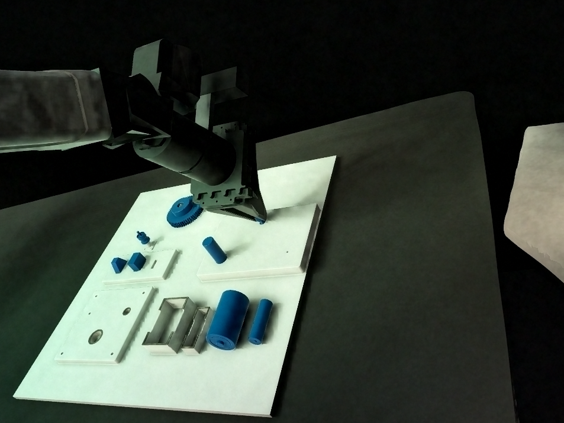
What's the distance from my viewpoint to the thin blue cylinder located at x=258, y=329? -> 51.3 cm
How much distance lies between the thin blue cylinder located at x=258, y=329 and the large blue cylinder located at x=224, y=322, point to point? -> 3.8 cm
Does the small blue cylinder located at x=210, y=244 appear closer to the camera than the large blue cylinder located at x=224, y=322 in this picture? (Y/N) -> N
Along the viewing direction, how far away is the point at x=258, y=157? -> 80.7 cm
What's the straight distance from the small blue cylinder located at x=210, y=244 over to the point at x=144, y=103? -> 22.5 cm
